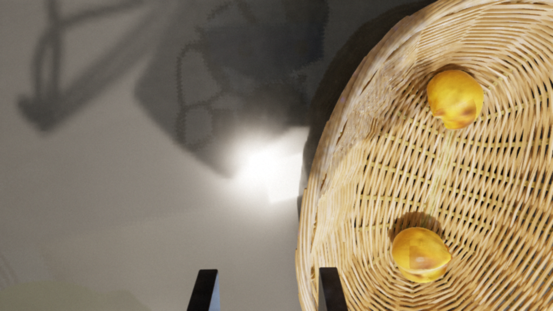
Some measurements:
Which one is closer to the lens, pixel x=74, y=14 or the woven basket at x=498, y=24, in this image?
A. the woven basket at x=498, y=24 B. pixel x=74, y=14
A. the woven basket at x=498, y=24

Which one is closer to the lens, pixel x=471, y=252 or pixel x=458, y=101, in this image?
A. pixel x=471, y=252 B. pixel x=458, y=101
B. pixel x=458, y=101

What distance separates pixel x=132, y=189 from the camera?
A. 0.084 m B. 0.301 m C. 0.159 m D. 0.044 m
B. 0.301 m

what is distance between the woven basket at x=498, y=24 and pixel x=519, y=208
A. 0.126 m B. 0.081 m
A. 0.126 m

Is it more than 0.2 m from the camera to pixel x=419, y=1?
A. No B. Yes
B. Yes

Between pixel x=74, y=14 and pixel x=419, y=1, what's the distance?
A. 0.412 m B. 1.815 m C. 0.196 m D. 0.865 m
C. 0.196 m

